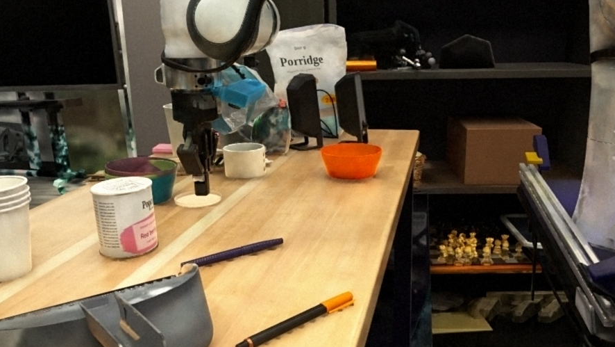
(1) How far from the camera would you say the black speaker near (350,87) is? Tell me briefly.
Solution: Estimated at 130 centimetres.
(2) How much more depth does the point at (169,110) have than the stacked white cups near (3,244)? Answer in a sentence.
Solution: The point at (169,110) sits 56 centimetres further back.
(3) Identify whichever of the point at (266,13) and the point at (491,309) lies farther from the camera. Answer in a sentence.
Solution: The point at (491,309) is the farther one.
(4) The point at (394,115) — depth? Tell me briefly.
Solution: Close to 232 centimetres.
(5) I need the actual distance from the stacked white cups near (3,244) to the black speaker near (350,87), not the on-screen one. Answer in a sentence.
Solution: It's about 83 centimetres.
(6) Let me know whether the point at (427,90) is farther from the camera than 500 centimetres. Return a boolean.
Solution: false
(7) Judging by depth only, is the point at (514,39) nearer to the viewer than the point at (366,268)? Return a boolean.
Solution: false
